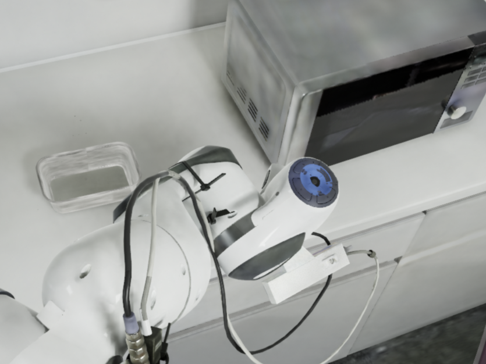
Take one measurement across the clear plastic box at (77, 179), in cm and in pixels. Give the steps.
Actual size ≈ 17.7 cm
Opposite edges: (40, 188), (138, 166)
Size in the image = √((138 - 40)² + (188 - 166)²) = 100 px
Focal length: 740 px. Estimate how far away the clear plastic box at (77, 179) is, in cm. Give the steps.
Depth = focal length · actual size / size in the image = 740 · 17.7 / 100 = 131.0 cm
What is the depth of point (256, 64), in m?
1.32
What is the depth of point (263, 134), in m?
1.40
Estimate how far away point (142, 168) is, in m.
1.41
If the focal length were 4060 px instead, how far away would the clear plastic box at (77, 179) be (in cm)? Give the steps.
Depth = focal length · actual size / size in the image = 4060 · 17.7 / 100 = 718.6 cm
